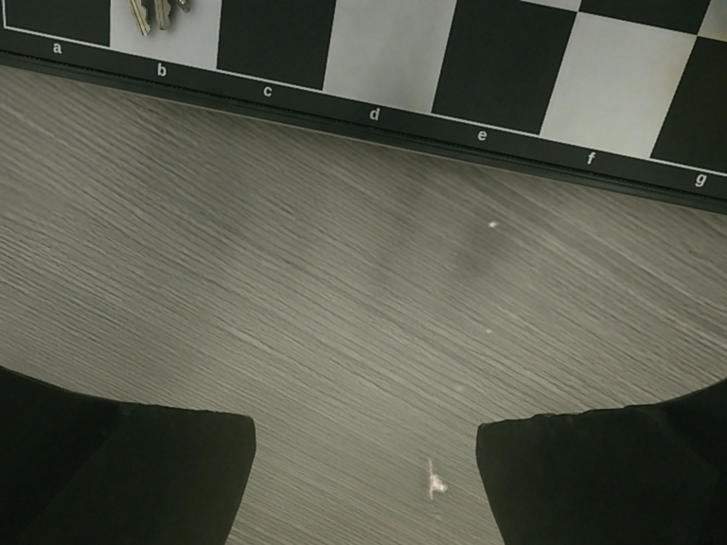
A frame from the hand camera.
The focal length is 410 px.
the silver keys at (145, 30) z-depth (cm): 12.9
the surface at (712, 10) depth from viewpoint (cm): 11.7
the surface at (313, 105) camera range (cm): 13.2
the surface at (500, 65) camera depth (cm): 12.5
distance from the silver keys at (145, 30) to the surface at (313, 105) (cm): 5.8
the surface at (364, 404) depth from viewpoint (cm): 18.7
